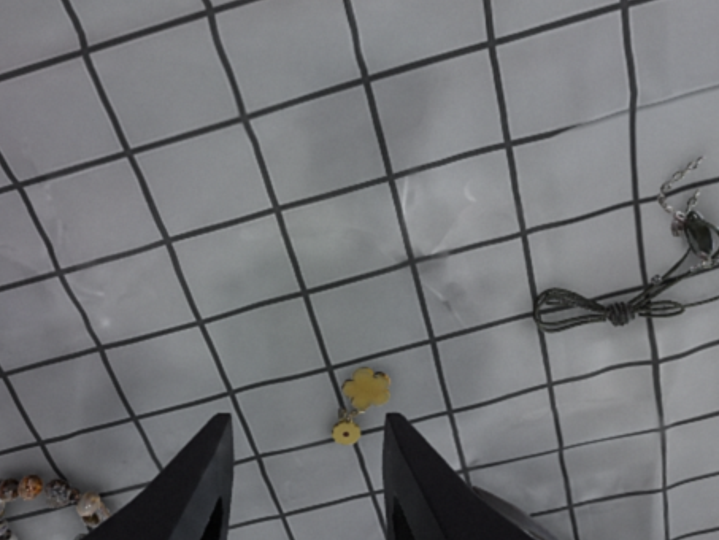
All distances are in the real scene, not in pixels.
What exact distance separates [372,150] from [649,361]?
6.26 inches

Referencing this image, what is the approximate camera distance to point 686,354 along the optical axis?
0.27 metres

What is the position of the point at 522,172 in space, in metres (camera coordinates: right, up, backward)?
(0.063, 0.039, -0.225)

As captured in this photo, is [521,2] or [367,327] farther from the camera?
[367,327]

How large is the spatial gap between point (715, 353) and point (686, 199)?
7.8 cm

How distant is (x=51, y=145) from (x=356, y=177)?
0.379 ft

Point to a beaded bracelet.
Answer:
(34,488)

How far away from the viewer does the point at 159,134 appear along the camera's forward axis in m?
0.20

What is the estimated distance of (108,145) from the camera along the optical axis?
0.21 metres

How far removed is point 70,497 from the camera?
0.27 meters

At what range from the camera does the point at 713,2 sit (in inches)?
7.91

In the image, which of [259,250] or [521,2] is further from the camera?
[259,250]

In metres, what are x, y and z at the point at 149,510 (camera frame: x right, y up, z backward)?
(-0.027, -0.030, -0.073)

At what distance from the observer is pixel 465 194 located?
0.23m

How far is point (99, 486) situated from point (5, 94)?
18.7 cm

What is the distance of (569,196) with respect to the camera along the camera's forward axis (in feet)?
0.76

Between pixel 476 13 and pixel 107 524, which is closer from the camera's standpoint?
pixel 107 524

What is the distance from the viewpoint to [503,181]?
0.746 ft

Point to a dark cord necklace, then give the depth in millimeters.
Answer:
(681, 223), 240 millimeters
